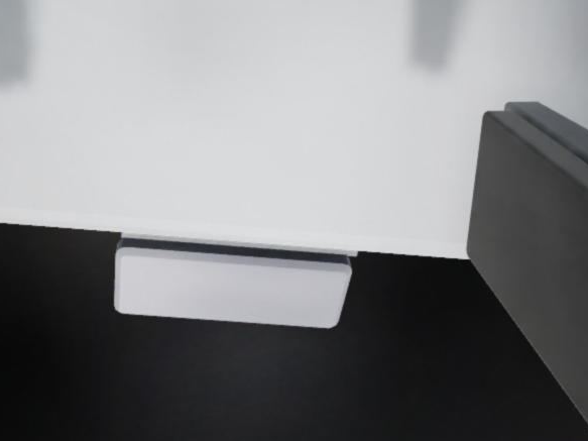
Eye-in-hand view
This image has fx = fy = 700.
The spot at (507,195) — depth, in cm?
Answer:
Approximately 7.8 cm.
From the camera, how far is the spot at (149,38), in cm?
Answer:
It's 11.3 cm away.
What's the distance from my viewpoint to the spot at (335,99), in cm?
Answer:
It's about 12.0 cm away.
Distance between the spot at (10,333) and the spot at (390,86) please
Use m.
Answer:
roughly 0.154 m
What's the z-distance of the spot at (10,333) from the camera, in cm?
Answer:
Estimated at 21.7 cm.
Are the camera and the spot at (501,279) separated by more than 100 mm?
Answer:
no
